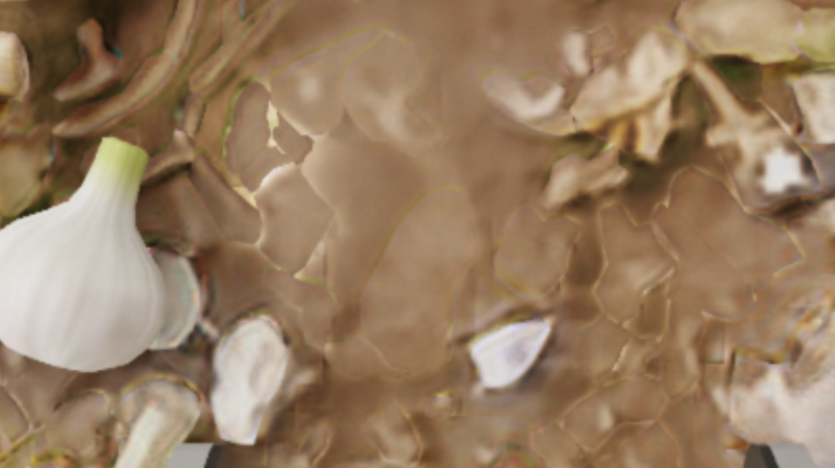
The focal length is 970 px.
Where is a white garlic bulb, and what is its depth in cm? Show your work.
Location: (82, 248)
Edges: (42, 212), (154, 338)
Span in the image = √((154 − 42)² + (338 − 212)²) = 169 px
Actual span ≈ 4.2 cm
Depth = focal length × actual span / span in the image = 970 × 4.2 / 169 = 24.1 cm
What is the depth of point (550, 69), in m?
0.269
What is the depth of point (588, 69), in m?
0.267
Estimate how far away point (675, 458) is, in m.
0.267
